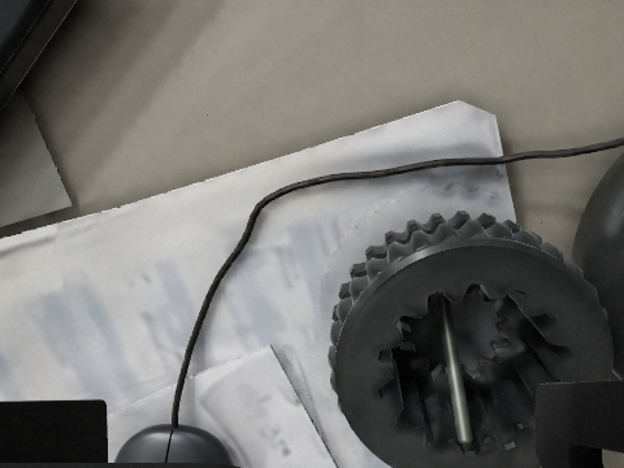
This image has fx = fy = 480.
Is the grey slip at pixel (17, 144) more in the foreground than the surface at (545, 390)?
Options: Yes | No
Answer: No
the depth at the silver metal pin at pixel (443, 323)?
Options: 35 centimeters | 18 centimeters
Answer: 18 centimeters
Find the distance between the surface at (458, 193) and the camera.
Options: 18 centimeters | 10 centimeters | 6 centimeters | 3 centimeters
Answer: 18 centimeters
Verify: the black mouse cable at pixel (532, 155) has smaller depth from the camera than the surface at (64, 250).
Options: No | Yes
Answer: Yes
